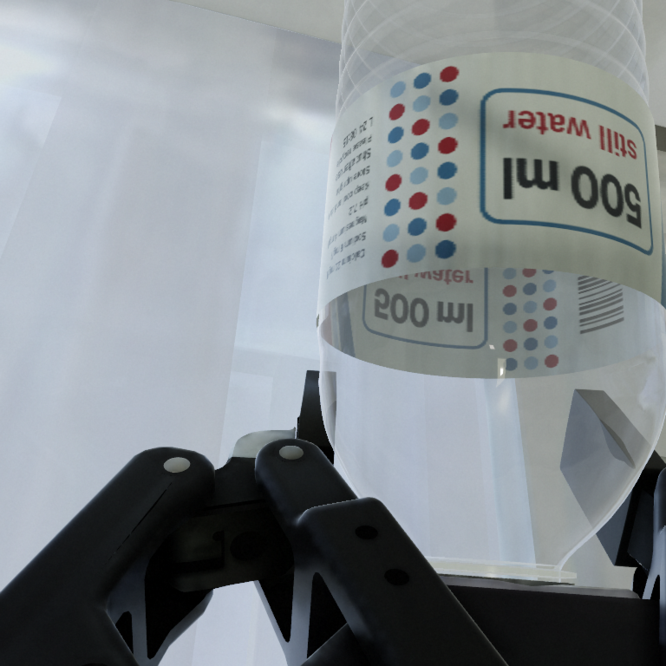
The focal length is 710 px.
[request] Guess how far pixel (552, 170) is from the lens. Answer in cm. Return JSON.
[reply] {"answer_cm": 11.0}
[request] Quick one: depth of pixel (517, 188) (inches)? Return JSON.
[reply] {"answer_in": 4.3}
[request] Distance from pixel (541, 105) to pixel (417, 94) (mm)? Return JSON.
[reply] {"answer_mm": 20}
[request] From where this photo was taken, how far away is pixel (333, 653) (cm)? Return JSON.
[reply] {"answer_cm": 8.2}
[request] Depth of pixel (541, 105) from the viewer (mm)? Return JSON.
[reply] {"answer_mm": 113}
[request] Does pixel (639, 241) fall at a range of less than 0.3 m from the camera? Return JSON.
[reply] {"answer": true}
